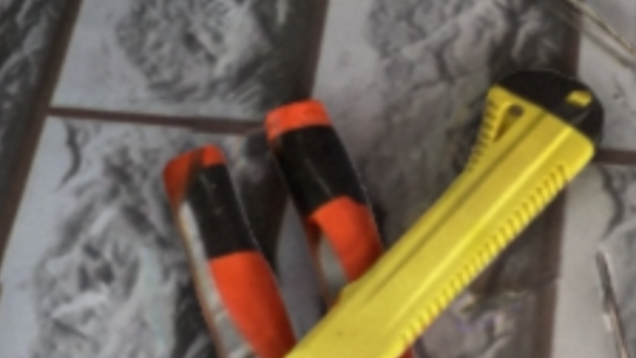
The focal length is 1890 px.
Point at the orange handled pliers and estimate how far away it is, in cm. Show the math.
Position in the image: (259, 350)
Opposite edges: (196, 295), (269, 269)
Size in pixels = sqrt((269 - 196)^2 + (295 - 269)^2) = 77 px
True size ≈ 2.5 cm
Depth = focal length * true size / size in pixels = 1890 * 2.5 / 77 = 61.4 cm
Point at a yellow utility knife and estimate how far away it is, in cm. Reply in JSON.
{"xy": [515, 152], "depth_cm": 61.4}
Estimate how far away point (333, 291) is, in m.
0.59
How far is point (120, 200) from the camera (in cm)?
64.6
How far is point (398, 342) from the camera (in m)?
0.57
